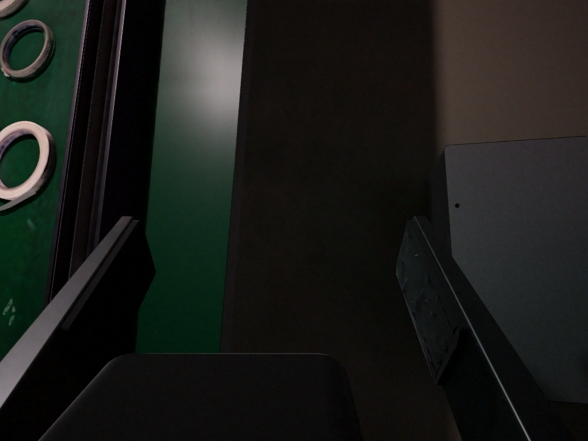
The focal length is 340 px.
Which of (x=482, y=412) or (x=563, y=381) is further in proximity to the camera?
(x=563, y=381)

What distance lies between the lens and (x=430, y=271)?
9.3 centimetres

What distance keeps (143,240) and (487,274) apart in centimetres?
77.5

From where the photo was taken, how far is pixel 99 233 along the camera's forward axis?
0.340 m

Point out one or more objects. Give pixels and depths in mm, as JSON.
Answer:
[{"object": "white tape roll", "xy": [7, 194], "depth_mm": 425}, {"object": "thin tape roll", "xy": [42, 62], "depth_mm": 461}]

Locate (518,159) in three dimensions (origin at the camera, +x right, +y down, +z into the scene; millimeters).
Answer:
(497, -134, 753)

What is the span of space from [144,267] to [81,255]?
1.082ft

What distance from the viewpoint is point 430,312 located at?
0.092 m

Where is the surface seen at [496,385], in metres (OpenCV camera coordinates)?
(0.039, 0.032, 0.066)

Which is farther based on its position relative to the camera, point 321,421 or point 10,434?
point 10,434

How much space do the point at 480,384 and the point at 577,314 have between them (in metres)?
0.818

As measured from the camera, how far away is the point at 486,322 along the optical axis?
0.253ft

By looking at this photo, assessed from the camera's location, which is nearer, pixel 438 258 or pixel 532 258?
pixel 438 258

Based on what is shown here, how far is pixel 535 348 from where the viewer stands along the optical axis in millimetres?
684

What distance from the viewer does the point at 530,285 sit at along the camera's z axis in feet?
2.316

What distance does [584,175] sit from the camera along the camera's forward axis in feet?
2.366

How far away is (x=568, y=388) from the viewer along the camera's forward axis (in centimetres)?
66.2

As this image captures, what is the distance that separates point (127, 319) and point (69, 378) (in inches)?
0.97
